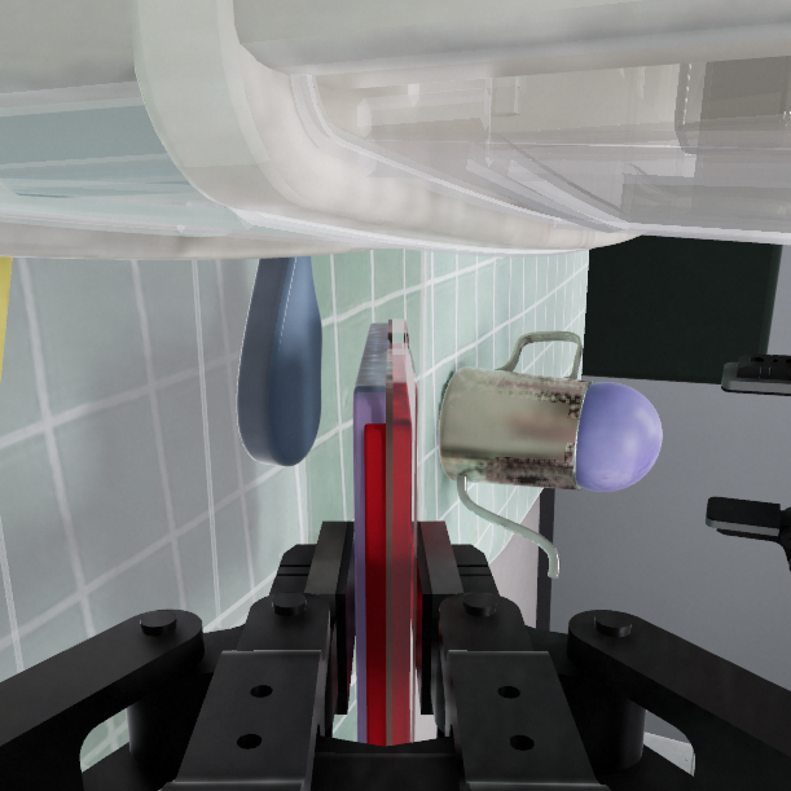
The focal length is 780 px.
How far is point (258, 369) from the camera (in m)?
0.235
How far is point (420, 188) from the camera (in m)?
0.061
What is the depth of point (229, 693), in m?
0.086
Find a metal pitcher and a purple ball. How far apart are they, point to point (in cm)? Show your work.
Metal pitcher: at (488, 412), depth ≈ 44.4 cm
Purple ball: at (625, 417), depth ≈ 42.0 cm
Gap across the image ≈ 7.0 cm
Depth gap = 44.4 − 42.0 = 2.4 cm
Total distance = √(gap across the image² + depth gap²) = √(7.0² + 2.4²) = 7.4 cm
